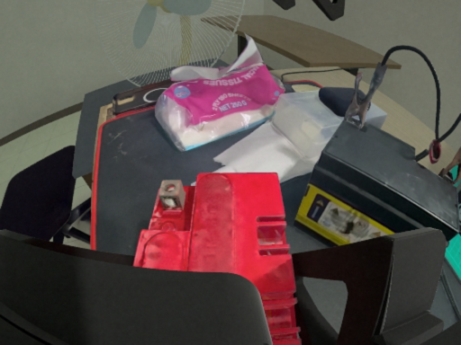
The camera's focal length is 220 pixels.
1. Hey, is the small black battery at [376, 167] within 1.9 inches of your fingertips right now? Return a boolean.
False
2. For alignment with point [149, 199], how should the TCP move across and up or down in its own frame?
Left by 2.9 inches / up by 1.0 inches
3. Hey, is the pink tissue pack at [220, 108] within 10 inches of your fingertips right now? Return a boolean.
True
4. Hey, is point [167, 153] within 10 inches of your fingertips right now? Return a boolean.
True
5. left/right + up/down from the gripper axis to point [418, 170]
Right by 5.4 inches / up by 2.0 inches
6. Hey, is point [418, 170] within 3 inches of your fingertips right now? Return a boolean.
False
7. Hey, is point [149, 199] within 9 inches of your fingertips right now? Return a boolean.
True
